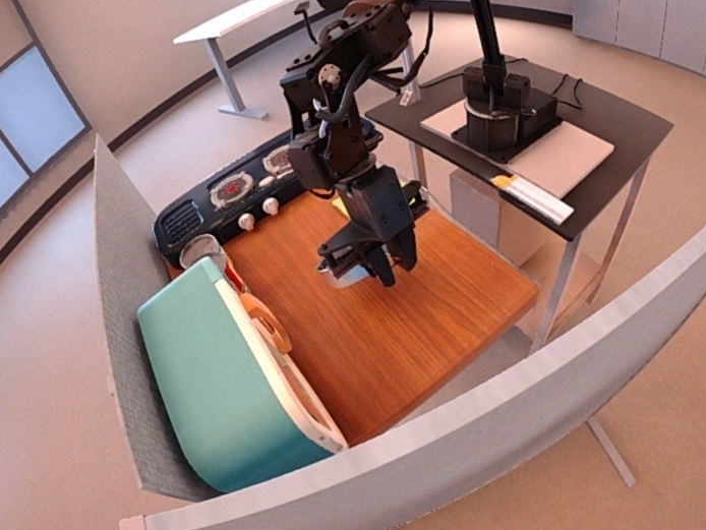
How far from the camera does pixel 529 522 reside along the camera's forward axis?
30.37 inches

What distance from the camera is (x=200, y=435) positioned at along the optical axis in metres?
0.251

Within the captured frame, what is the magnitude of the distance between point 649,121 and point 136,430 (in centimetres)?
95.9

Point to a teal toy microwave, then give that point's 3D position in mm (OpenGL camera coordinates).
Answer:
[211, 363], at (-117, -81, -290)

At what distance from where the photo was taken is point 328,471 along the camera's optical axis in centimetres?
17.9

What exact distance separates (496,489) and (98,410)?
5.118 ft

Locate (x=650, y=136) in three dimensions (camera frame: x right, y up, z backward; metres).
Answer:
(0.588, 0.256, -0.558)

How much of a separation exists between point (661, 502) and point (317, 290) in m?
1.126

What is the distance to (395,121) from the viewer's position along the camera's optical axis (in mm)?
744

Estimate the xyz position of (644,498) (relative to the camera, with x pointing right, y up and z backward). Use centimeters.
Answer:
(81.4, -65.5, -69.2)

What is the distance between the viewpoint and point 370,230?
271 mm

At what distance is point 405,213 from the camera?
261 mm

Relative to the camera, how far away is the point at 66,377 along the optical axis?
145.3 cm

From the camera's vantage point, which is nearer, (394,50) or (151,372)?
(394,50)

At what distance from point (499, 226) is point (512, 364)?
0.480m

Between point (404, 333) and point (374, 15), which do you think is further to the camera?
point (404, 333)

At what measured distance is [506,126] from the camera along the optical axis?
54.4 centimetres

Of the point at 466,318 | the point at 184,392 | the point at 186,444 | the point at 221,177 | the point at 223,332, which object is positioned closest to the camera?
the point at 186,444
